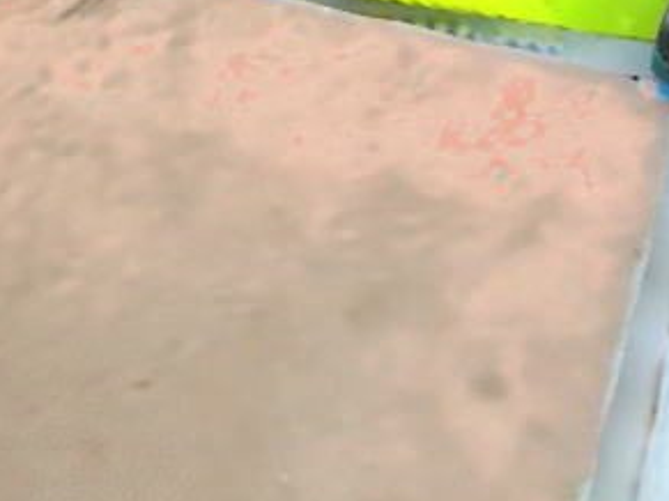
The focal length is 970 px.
<question>Let me know the depth of the point at [86, 148].
(A) 37.4cm
(B) 19.3cm</question>
<answer>B</answer>
<question>Less than 30cm between the lens and the point at [483, 249]?
(A) No
(B) Yes</question>
<answer>B</answer>
<question>Depth to the point at [175, 430], please.
(A) 37.4cm
(B) 17.9cm</question>
<answer>B</answer>
<question>So is the point at [19, 297] further from the camera than 10cm, would you say?
(A) No
(B) Yes</question>
<answer>B</answer>
<question>Find out if the point at [548, 490] is farther than 20cm from the camera
(A) Yes
(B) No</question>
<answer>B</answer>
